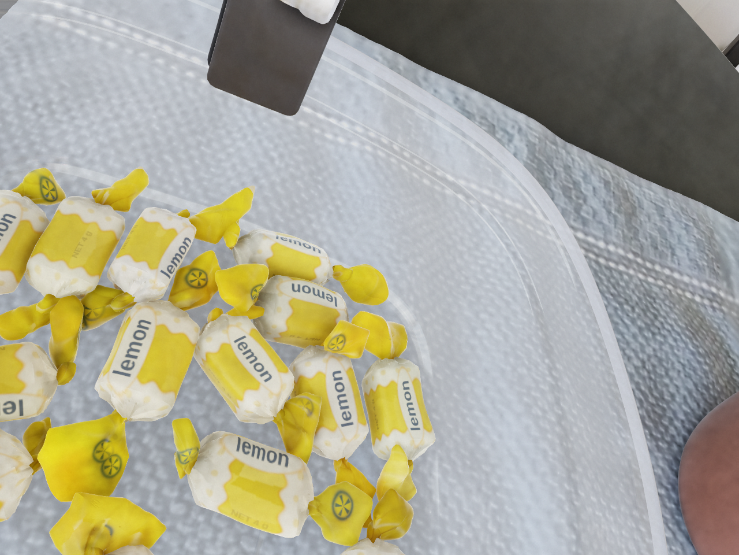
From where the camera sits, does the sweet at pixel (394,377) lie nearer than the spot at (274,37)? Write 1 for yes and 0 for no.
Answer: 0
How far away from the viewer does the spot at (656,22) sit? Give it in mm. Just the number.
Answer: 433
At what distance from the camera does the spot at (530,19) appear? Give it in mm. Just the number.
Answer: 365
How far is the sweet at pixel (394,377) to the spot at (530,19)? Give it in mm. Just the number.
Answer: 287
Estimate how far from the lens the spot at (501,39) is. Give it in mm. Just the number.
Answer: 342
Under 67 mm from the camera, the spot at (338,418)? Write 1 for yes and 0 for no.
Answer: 0
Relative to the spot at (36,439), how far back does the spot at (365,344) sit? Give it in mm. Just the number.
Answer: 36
